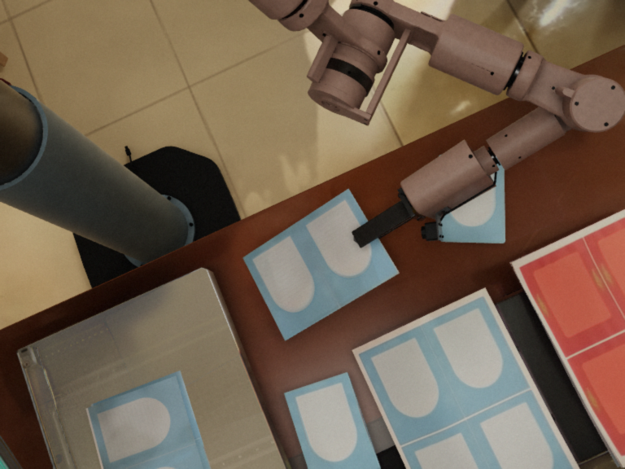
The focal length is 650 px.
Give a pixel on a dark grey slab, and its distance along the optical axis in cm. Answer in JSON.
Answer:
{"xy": [534, 360], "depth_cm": 90.1}

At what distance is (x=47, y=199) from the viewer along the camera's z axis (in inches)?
43.02

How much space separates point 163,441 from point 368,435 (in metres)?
0.288

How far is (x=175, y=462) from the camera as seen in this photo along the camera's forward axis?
2.970 feet

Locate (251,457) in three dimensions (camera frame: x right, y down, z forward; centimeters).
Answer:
(-8.5, 30.8, 89.8)

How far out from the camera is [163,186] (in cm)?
179.2

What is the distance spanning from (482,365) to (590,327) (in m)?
0.157

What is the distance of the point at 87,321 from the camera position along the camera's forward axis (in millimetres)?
960

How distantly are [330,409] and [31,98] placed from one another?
667 mm

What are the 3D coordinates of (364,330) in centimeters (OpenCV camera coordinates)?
(7.7, 14.2, 95.6)

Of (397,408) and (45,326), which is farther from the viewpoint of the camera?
(45,326)

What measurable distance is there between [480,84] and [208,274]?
463mm

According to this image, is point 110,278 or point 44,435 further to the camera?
point 110,278

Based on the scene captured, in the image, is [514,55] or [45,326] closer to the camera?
[514,55]

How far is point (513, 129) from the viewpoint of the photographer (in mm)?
812

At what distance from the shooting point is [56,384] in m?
0.947

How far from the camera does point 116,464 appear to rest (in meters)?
0.913

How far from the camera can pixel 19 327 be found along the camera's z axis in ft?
3.315
